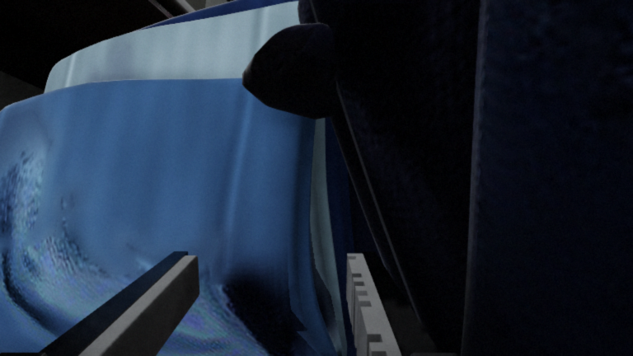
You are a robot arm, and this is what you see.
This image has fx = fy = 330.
Q: gripper has to go left to reach the spot at x=413, y=18? Reply YES or NO.
A: NO.
Q: Forward distance along the tool axis, fingertips to the spot at x=257, y=11? In inches, please.
A: About 4.7 inches.
Q: Is the pointing axis of your fingers within 2 inches of the spot at x=257, y=11? Reply YES or NO.
A: NO.
Q: Looking at the gripper, is the spot at x=349, y=86 off to its left or its right?
A: Right.
Q: 2 inches forward along the gripper axis — would that still leave it short of the spot at x=413, y=18? Reply YES or NO.
A: NO.
Q: wrist cam: the spot at x=413, y=18 above or below the jaws' center line, how far
In inches, please.
A: Up 2.8 inches.
